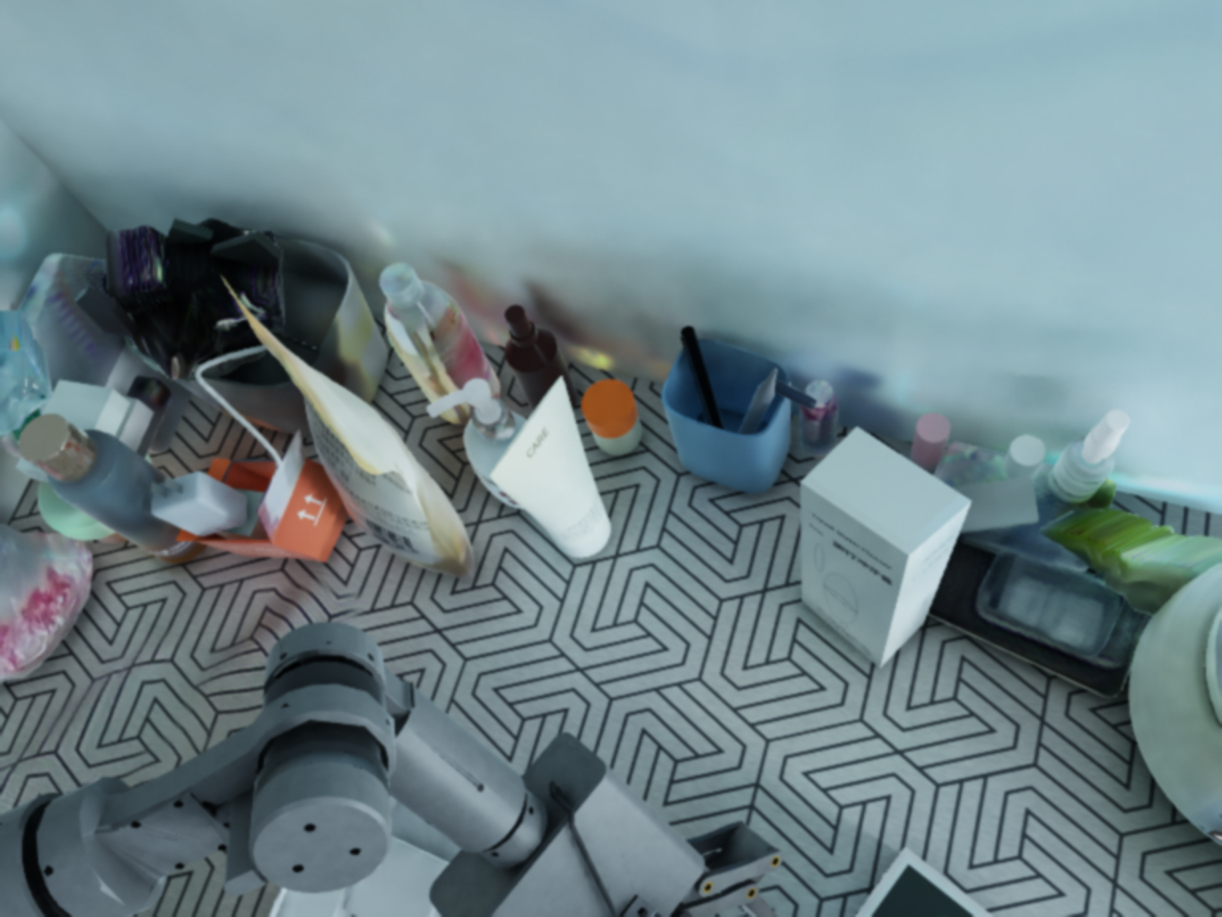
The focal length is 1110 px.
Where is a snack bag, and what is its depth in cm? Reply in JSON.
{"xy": [368, 459], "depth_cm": 63.6}
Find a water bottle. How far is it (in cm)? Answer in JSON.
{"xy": [444, 355], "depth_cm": 76.3}
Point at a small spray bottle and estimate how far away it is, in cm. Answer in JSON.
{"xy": [1071, 468], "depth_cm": 68.6}
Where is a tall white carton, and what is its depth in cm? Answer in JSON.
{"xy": [855, 550], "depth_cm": 59.3}
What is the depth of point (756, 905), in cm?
58.4
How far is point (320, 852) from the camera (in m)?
0.368
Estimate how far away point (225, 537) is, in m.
0.812
